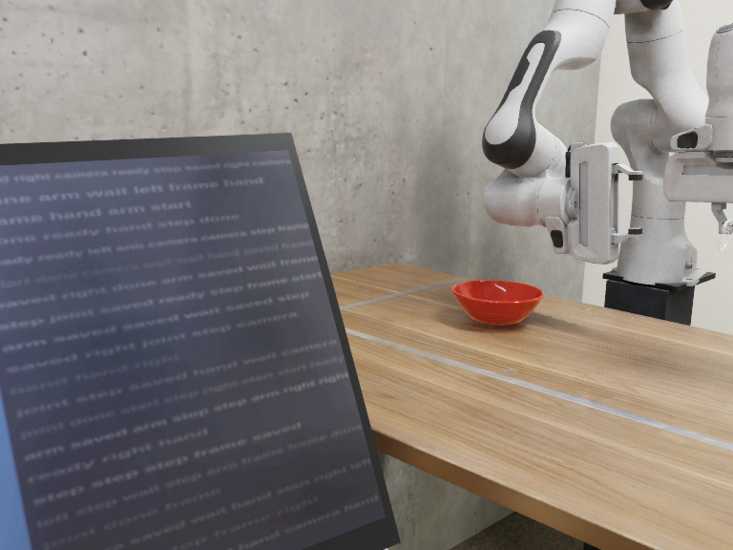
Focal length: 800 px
Based on this photo, what's the distance between the red bowl at pixel (516, 298) and point (340, 257)? No need to be exact.
Answer: Between the red bowl at pixel (516, 298) and point (340, 257), the distance is 0.5 meters.
Is the red bowl at pixel (516, 298) more in the foreground than point (340, 257)?
Answer: yes
Out of point (554, 302) and point (447, 114), which one is the farther away?
Answer: Of the two, point (554, 302) and point (447, 114), the farther is point (447, 114).
what depth is point (243, 13) at
No need to be exact.
Answer: The z-distance from the camera to point (243, 13) is 1.5 meters.
is point (445, 411) nearer to camera compared to point (352, 305)
Answer: yes
How far do you reckon point (445, 411) is from point (554, 302)? No need to be exact.
Answer: The direct distance between point (445, 411) and point (554, 302) works out to 0.6 meters.
